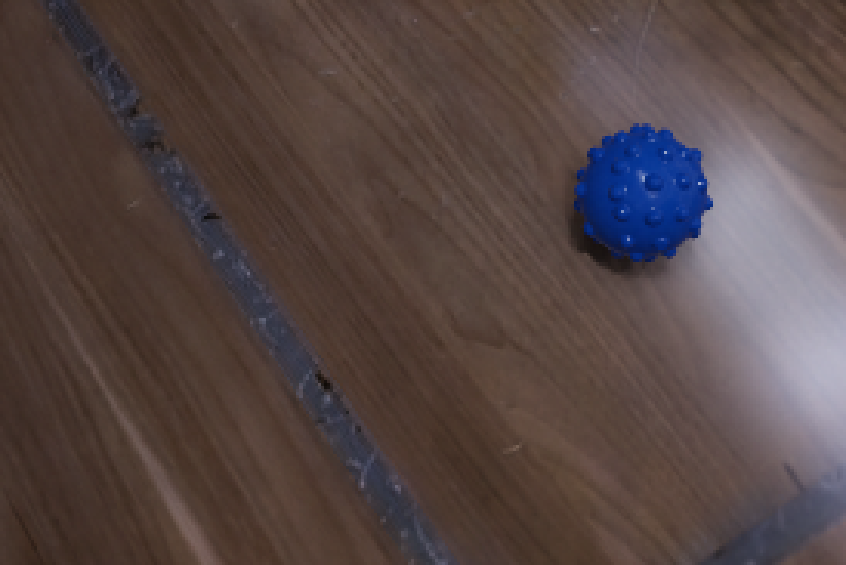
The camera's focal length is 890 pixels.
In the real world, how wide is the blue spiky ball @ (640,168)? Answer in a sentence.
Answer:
The blue spiky ball @ (640,168) has a width of 0.061 m.
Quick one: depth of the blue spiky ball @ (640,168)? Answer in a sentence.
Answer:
The blue spiky ball @ (640,168) sits 0.384 m from the camera.
